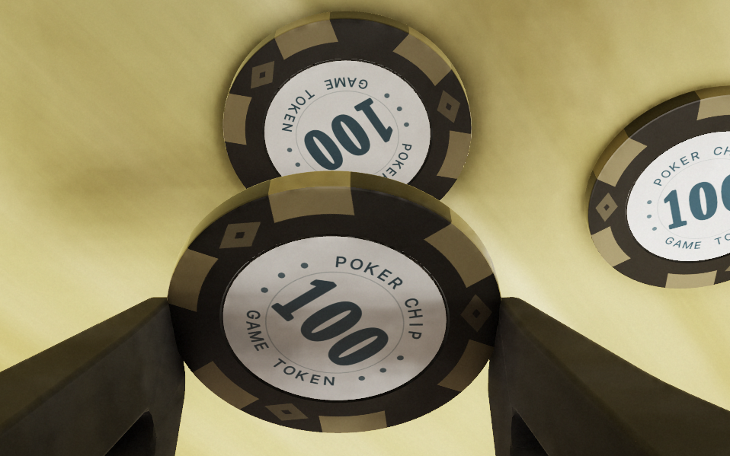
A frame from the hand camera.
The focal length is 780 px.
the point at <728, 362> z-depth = 16.1 cm
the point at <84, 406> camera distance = 6.6 cm
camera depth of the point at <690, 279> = 14.3 cm
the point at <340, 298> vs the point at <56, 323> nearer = The point at <340, 298>
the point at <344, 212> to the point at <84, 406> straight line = 3.3 cm
